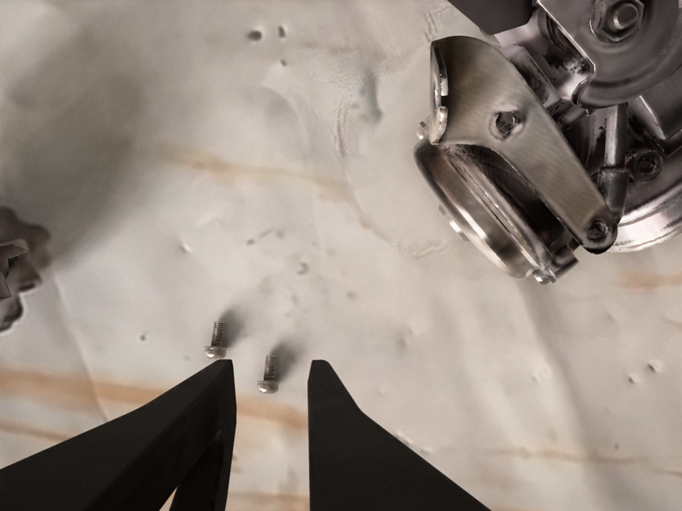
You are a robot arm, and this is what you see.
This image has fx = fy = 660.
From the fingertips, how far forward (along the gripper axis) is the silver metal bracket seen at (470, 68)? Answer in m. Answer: 0.066
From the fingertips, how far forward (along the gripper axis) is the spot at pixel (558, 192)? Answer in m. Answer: 0.064
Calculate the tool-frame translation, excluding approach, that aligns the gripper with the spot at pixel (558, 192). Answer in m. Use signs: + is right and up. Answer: +0.073, +0.018
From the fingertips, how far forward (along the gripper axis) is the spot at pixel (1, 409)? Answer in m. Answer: 0.110
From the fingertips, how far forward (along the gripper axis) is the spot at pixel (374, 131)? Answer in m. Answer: 0.151
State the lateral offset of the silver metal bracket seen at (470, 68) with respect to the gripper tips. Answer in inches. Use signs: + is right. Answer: +1.8
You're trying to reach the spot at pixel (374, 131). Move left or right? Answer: right
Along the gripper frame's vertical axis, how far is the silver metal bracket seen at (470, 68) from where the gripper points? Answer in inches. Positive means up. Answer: +2.0
